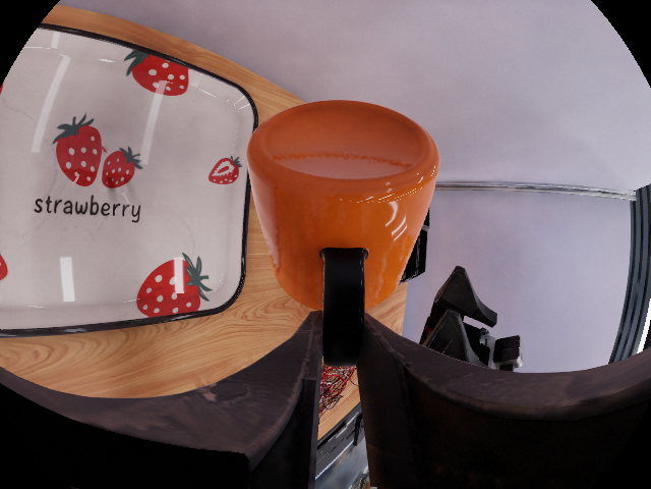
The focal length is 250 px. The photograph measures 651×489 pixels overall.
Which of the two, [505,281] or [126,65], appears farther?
[505,281]

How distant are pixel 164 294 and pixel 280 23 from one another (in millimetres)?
309

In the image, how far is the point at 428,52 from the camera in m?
0.218

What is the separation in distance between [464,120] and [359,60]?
24.3cm

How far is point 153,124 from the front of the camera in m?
0.183

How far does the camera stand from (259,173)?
81 millimetres

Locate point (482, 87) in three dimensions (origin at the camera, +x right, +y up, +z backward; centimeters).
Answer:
(22.6, 22.6, -25.7)

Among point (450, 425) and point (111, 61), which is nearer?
point (450, 425)

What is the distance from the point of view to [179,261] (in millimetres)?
224

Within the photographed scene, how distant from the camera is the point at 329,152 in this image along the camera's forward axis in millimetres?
88

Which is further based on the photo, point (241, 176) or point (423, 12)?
point (241, 176)

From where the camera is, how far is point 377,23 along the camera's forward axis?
185 millimetres

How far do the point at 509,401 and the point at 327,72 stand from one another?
37.2 cm

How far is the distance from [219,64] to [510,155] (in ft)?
2.104

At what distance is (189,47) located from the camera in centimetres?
19.4

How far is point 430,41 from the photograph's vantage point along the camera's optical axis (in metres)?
0.197

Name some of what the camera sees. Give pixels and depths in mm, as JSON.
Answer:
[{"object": "orange mug", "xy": [337, 154], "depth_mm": 87}]

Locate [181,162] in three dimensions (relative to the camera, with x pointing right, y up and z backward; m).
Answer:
(-0.147, 0.084, -0.216)
